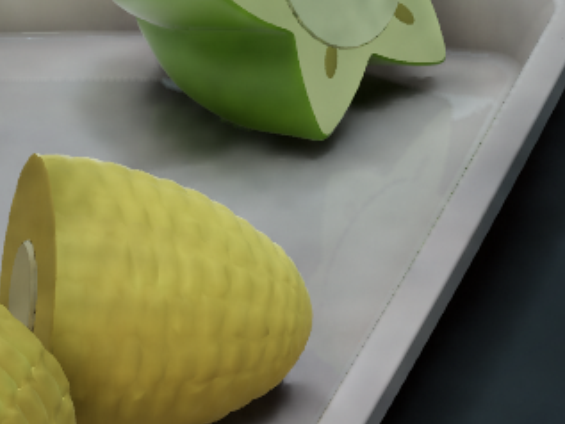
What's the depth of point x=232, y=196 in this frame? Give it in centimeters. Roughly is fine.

58 cm.

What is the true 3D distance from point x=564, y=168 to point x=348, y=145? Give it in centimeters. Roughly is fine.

Just about 3 cm.

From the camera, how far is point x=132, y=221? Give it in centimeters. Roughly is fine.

The camera is 50 cm from point x=132, y=221.

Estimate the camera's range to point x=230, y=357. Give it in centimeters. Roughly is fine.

The camera is 50 cm from point x=230, y=357.

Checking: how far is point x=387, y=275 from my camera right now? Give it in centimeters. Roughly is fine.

Looks like 55 cm.

